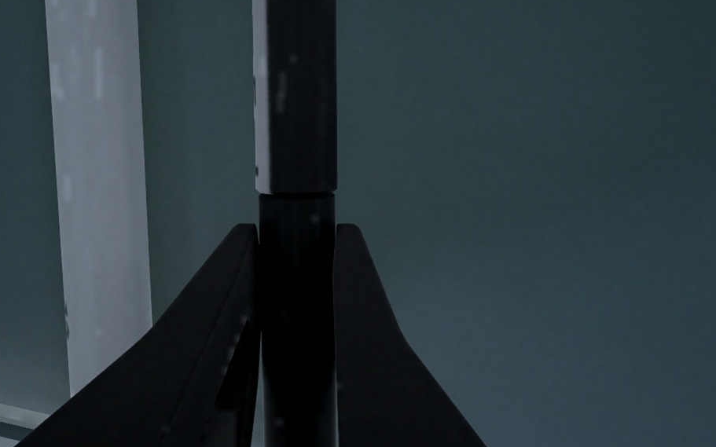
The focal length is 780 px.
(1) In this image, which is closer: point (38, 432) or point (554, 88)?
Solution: Point (38, 432), it seems.
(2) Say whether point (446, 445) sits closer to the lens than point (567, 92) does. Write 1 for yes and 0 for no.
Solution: 1
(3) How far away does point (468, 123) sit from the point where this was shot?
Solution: The camera is 14.4cm from point (468, 123).
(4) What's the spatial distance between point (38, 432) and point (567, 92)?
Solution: Close to 10.7cm.
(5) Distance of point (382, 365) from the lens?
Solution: Close to 8.2cm.
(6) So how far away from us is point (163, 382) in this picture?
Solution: Looks like 8.0cm.
